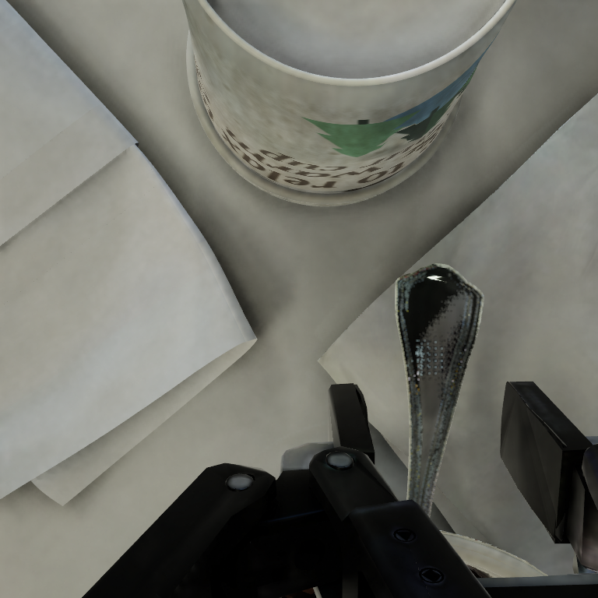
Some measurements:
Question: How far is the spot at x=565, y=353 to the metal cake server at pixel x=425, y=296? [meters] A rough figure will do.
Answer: 0.11m.

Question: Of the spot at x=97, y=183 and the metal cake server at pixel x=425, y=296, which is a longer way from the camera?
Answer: The spot at x=97, y=183.

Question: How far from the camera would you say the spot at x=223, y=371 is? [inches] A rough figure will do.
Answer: 10in.

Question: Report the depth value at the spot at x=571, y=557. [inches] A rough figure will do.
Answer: 10in.

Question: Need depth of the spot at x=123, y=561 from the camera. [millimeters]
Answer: 95mm.

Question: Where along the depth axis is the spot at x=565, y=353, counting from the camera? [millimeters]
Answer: 230mm.

